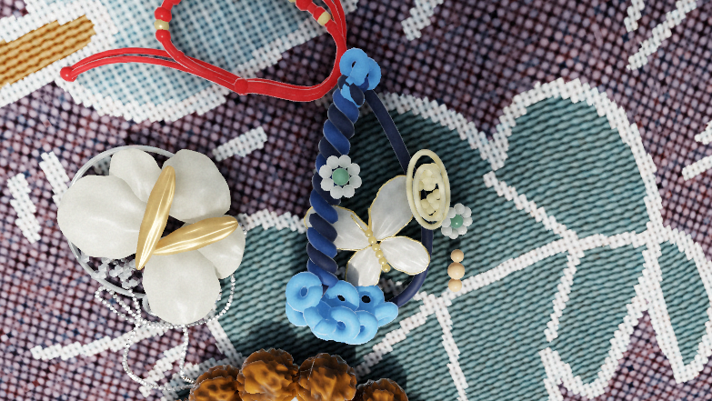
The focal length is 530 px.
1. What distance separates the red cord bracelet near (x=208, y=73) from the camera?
about 167 millimeters
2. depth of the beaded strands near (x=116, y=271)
about 177 millimeters
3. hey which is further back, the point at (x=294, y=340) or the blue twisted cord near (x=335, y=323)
the point at (x=294, y=340)
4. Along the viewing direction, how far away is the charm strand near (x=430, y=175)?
about 157 millimeters
